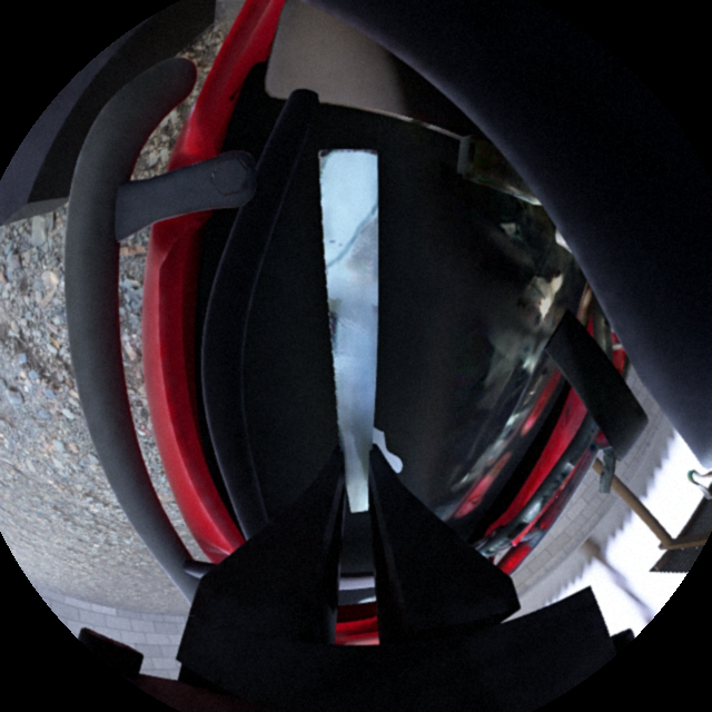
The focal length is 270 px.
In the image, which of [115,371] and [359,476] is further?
[359,476]

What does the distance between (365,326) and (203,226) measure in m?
0.076

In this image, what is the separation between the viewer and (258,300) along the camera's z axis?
0.094 metres

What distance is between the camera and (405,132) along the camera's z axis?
0.074m

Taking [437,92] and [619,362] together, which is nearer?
[437,92]

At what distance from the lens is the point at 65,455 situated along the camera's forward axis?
539 mm

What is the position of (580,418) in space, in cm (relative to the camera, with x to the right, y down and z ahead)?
(15.7, 4.4, 14.2)

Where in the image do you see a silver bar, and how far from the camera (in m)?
(356, 408), 0.084 m

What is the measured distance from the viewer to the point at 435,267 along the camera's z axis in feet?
0.304

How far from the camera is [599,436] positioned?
5.53 inches

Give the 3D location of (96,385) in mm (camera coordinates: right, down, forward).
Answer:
(-87, 10, 62)

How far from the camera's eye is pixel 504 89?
0.073ft

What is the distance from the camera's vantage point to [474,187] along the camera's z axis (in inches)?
3.22

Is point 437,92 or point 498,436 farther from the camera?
point 498,436

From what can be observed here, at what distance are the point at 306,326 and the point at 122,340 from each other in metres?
0.737

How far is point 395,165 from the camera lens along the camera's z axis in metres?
0.078

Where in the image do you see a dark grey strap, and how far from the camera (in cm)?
(626, 414), 7.0 cm

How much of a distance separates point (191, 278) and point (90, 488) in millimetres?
1330

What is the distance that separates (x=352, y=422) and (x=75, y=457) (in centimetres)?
118.9
